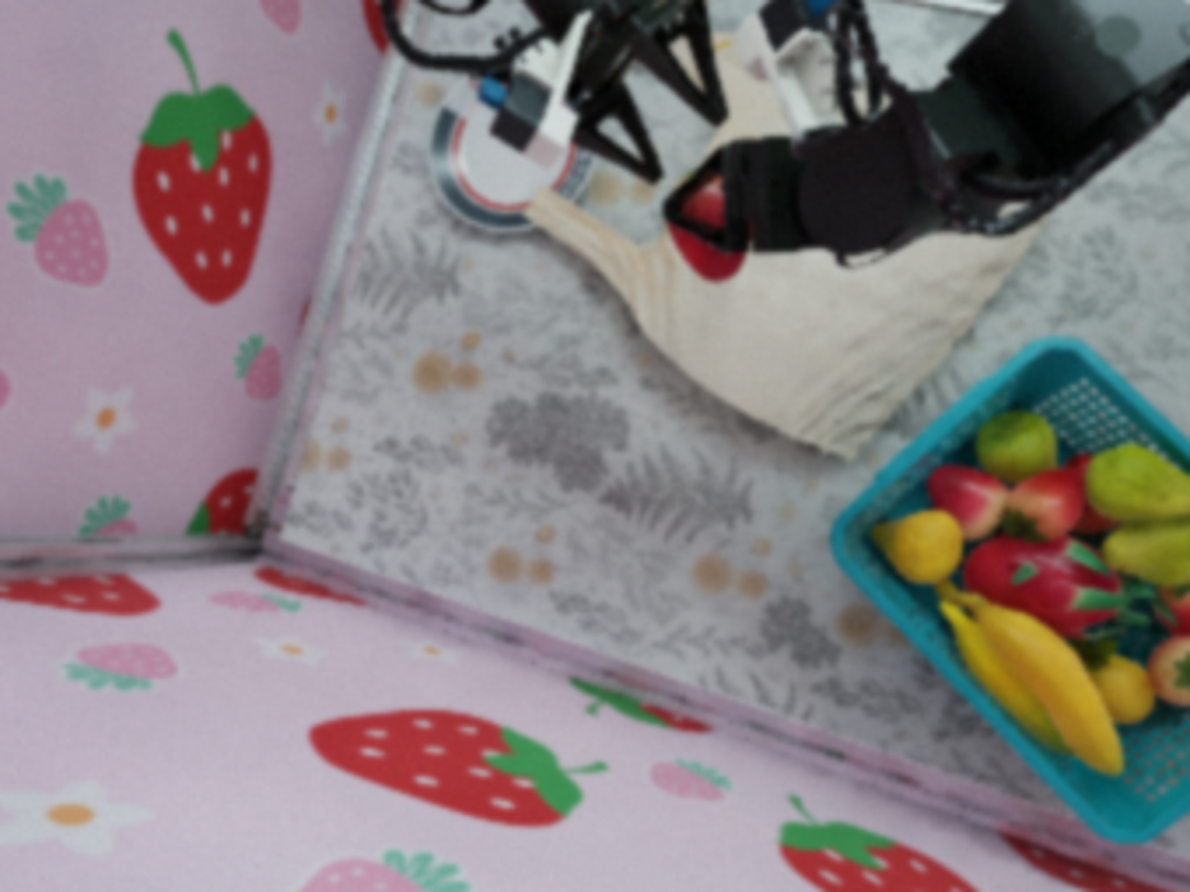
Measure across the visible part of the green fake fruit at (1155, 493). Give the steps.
True size ~ 5.2 cm
Edges: (1155, 451), (1155, 517)
Size in pixels = 517 - 451 = 66 px
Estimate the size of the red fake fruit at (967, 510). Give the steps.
True size ~ 6.2 cm
Edges: (967, 469), (967, 538)
Size in pixels = 538 - 469 = 69 px
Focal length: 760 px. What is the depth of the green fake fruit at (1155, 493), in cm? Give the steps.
Depth = focal length * true size / size in pixels = 760 * 5.2 / 66 = 59.9 cm
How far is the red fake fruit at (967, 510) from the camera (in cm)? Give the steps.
Depth = focal length * true size / size in pixels = 760 * 6.2 / 69 = 68.3 cm
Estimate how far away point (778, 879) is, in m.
0.50
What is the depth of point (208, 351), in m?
0.75
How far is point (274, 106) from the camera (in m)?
0.73
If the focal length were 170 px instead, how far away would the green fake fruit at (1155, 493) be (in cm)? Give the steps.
Depth = focal length * true size / size in pixels = 170 * 5.2 / 66 = 13.4 cm
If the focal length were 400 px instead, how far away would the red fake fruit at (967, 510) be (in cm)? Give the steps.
Depth = focal length * true size / size in pixels = 400 * 6.2 / 69 = 35.9 cm
